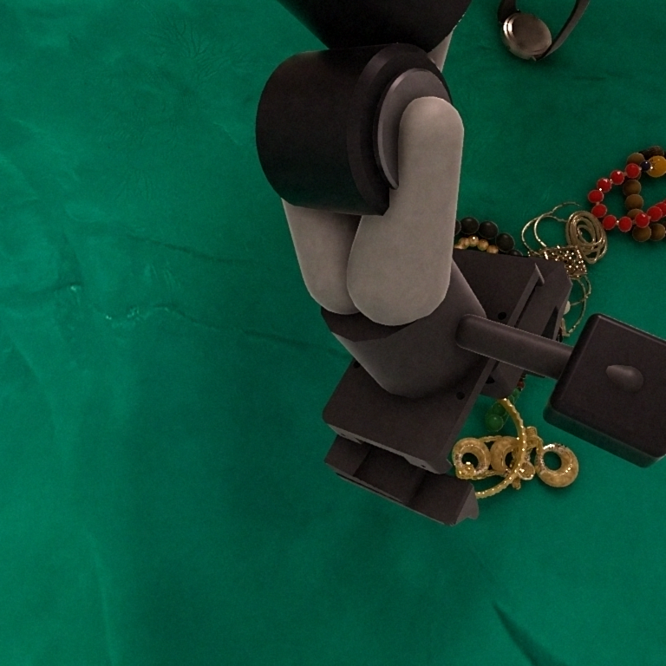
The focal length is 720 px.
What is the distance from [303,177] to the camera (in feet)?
0.818

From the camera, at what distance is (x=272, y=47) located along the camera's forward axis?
1.602 feet

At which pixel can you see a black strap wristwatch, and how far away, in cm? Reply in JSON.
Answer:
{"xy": [525, 37], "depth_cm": 53.3}

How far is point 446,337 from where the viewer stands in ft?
0.926

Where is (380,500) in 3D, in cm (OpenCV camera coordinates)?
(2.7, 9.6, 41.2)

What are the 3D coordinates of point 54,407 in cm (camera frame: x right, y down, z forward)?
(-14.4, 3.8, 37.3)

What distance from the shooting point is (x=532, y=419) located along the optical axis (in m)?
0.448

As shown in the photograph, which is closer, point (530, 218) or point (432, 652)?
point (432, 652)

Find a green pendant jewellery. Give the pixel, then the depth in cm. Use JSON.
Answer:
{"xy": [492, 415], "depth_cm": 43.5}

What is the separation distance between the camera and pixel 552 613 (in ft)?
1.346

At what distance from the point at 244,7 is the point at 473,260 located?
27.8 cm

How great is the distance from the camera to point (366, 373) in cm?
32.7

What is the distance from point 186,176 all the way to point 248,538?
0.725ft

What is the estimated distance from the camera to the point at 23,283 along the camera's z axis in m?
0.398

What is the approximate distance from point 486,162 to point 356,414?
10.21 inches

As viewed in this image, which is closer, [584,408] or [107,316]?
[584,408]

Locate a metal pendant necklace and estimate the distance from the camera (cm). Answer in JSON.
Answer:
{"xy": [580, 257], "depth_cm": 47.4}

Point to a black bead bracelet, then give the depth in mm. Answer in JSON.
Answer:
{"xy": [500, 240], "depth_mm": 473}

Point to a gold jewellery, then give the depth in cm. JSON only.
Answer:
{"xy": [495, 453], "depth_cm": 42.7}

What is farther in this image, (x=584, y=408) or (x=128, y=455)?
(x=128, y=455)

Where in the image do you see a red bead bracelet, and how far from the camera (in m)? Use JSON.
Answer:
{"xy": [655, 163], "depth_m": 0.510}

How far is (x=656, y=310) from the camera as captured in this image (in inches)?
19.37

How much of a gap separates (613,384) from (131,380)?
9.60 inches
